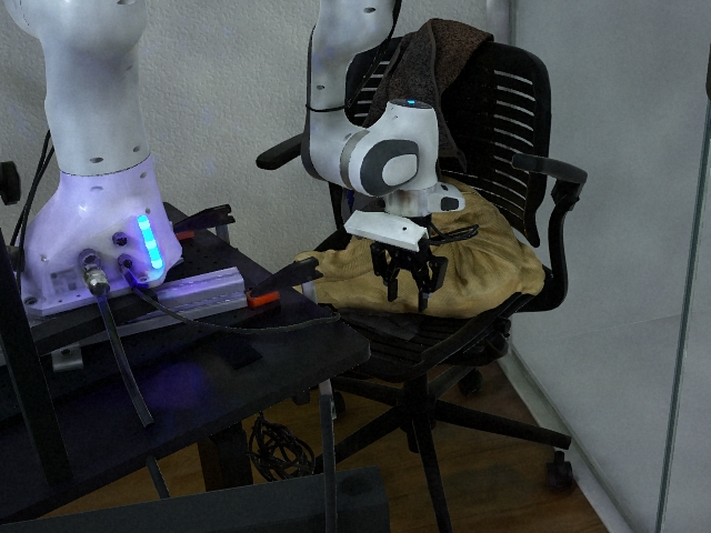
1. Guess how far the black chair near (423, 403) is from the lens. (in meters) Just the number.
1.84
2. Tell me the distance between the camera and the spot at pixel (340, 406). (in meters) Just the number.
2.12
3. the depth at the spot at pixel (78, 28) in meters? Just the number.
0.90
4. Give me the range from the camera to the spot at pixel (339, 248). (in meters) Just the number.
1.84
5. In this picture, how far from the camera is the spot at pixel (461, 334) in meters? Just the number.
1.52
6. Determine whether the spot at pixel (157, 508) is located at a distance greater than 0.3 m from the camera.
yes
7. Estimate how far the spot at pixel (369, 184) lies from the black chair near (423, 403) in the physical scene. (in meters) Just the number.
0.68
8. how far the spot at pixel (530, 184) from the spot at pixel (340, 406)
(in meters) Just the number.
0.80
